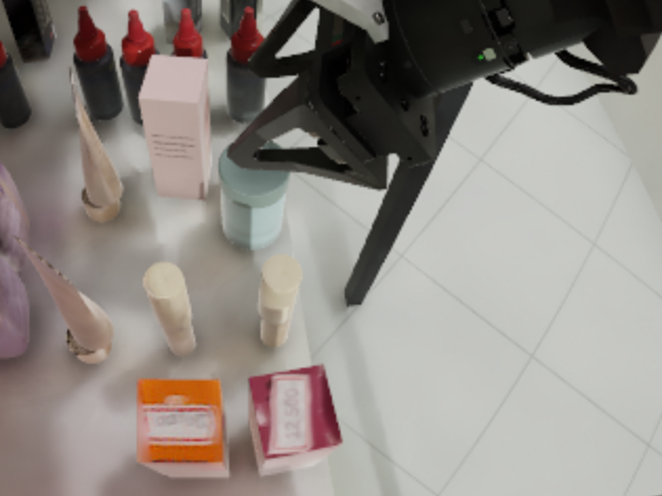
Operator: distance from camera to the beige cosmetic container at (85, 320)?
Robot: The beige cosmetic container at (85, 320) sits about 25.8 centimeters away.
Operator: From this vantage point, how far off is the surface at (337, 26)?
Robot: 22.7 centimeters or so.
Operator: How far away from the viewer does the pink box at (177, 135) sit?
Robot: Depth: 31.5 centimeters.
